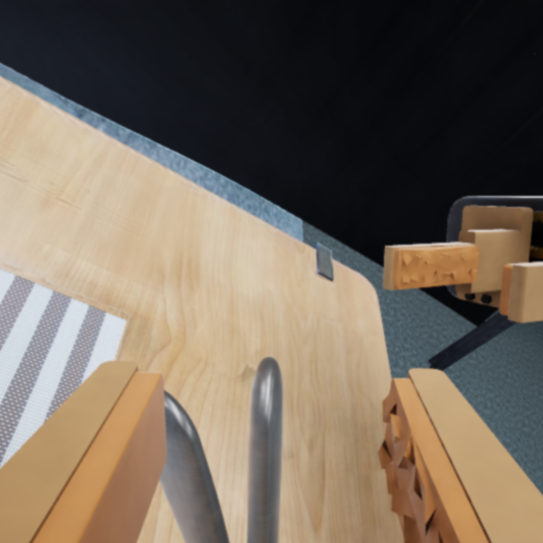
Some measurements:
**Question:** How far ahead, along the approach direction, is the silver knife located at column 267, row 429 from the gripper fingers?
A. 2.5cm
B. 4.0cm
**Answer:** A

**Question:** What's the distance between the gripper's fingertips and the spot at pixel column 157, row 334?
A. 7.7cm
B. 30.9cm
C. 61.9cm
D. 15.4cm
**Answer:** B

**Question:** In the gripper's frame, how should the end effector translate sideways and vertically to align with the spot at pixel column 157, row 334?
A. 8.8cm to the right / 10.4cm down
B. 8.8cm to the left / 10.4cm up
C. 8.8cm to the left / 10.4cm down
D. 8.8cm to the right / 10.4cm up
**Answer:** C

